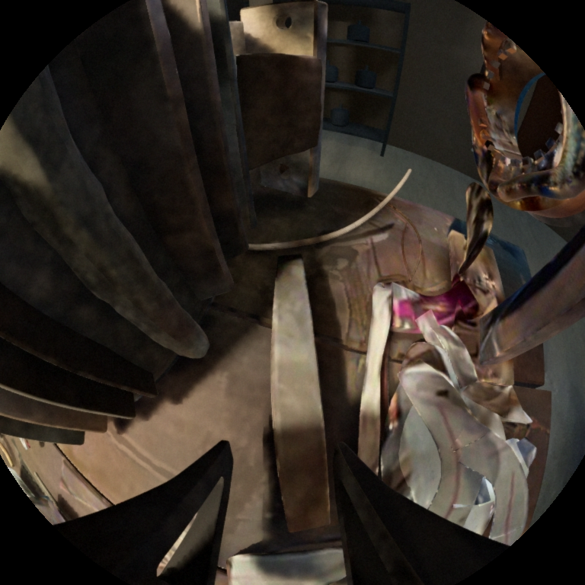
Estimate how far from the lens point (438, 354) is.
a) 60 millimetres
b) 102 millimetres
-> b) 102 millimetres
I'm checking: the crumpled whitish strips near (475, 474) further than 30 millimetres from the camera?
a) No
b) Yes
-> b) Yes
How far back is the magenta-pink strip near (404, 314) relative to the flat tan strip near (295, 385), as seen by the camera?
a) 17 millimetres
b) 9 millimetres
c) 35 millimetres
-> c) 35 millimetres
